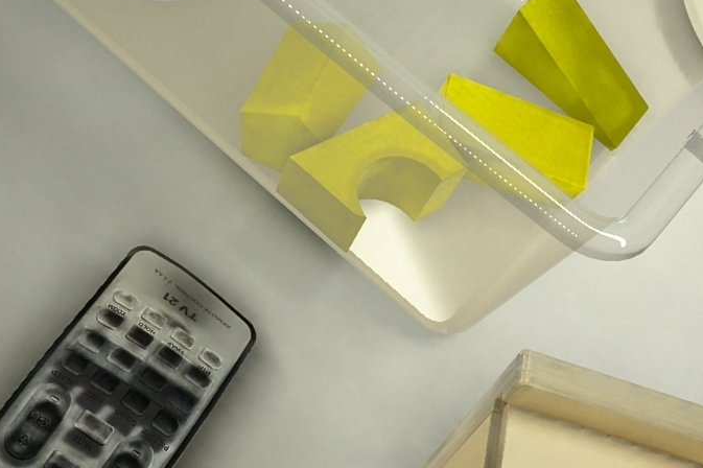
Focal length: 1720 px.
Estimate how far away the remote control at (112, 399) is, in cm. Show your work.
Actual size ≈ 5.0 cm
Edge pixels: (48, 349), (182, 454)
Size in pixels = √((182 - 48)² + (454 - 349)²) = 170 px
Depth = focal length · actual size / size in pixels = 1720 · 5.0 / 170 = 50.6 cm
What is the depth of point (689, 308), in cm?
63.4
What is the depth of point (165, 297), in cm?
53.1
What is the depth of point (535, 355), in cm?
42.3
